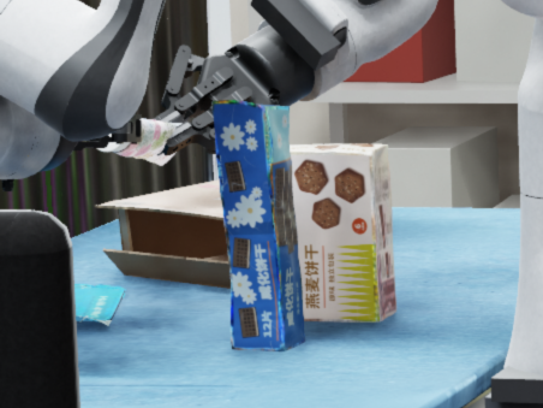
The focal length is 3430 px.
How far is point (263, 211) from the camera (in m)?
2.845
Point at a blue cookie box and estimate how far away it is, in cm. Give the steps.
Location: (260, 225)
Opposite edges: (250, 102), (268, 351)
Span in pixels = sqrt((268 - 250)^2 + (351 - 102)^2) = 250 px
Actual span ≈ 20.9 cm
Distance = focal length * actual span / span in pixels = 3430 * 20.9 / 250 = 286.7 cm
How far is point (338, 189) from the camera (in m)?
2.966
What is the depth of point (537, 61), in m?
2.671
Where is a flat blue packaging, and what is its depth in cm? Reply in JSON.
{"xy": [101, 306], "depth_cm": 308.7}
